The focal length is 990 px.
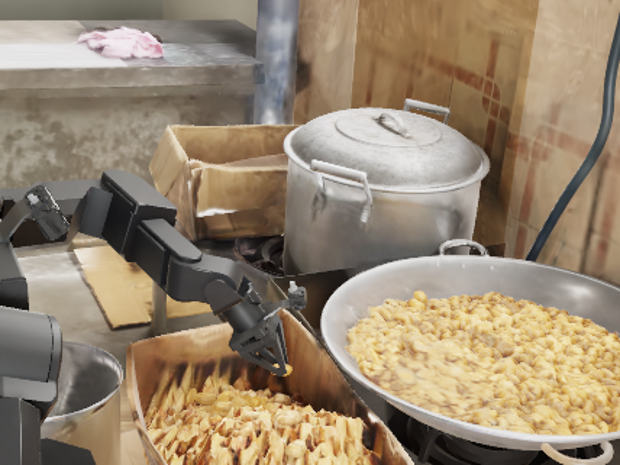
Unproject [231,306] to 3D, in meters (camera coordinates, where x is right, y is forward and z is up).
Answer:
(-0.121, 1.528, -0.114)

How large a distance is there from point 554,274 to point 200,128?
994 mm

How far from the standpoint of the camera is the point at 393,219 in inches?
74.45

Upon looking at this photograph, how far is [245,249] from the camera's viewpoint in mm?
2432

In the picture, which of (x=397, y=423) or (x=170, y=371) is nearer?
(x=170, y=371)

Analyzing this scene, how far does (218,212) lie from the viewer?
2229 millimetres

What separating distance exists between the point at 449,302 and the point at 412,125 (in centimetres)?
40.5

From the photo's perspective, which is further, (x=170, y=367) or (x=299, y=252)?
(x=299, y=252)

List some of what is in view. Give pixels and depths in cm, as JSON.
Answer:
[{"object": "pink cloth", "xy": [131, 42], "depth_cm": 290.6}, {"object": "lidded aluminium pot", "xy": [412, 164], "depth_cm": 188.8}]

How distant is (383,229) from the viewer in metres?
1.90

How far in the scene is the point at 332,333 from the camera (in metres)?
1.62

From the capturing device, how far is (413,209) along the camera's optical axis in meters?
1.89

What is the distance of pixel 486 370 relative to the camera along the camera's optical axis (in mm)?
1616

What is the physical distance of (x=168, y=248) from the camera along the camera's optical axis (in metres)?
1.55

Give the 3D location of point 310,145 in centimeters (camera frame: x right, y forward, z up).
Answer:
(0.2, 196.3, 17.1)

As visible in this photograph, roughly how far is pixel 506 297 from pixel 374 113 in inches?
19.47

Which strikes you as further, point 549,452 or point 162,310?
point 162,310

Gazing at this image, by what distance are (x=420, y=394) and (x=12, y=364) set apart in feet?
2.30
